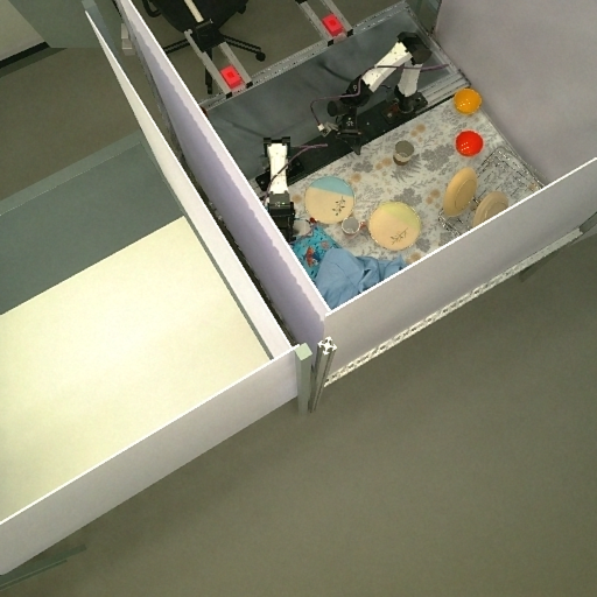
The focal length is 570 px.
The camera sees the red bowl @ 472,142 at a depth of 7.7 feet.
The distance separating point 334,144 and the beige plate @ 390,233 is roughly 1.5 feet.
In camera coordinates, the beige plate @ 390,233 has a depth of 7.4 feet.
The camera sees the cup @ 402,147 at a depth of 7.6 feet.
